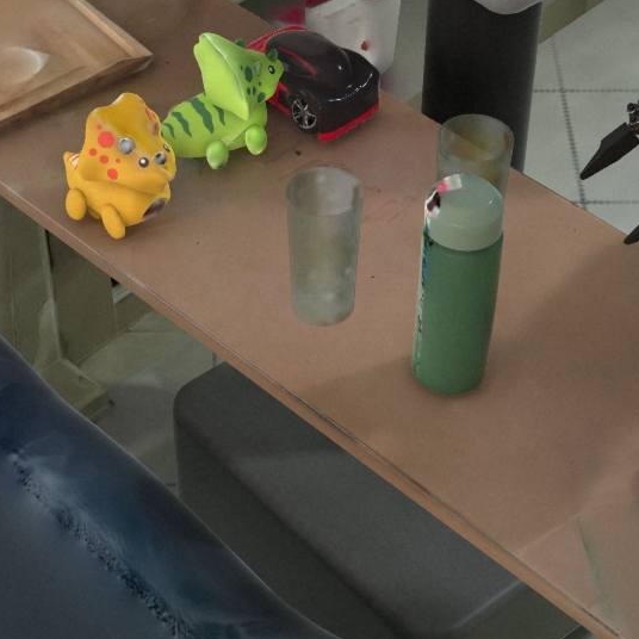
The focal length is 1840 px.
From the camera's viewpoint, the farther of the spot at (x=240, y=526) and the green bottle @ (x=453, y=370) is the spot at (x=240, y=526).
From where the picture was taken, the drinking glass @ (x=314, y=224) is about 5ft away.
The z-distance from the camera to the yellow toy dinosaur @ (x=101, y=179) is 6ft.
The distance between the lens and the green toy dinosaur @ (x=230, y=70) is 6ft.
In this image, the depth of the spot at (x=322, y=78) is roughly 6ft.
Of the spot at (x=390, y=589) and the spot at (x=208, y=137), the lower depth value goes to the spot at (x=208, y=137).
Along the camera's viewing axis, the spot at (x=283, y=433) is 8ft out.
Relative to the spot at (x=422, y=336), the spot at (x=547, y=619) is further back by 3ft.
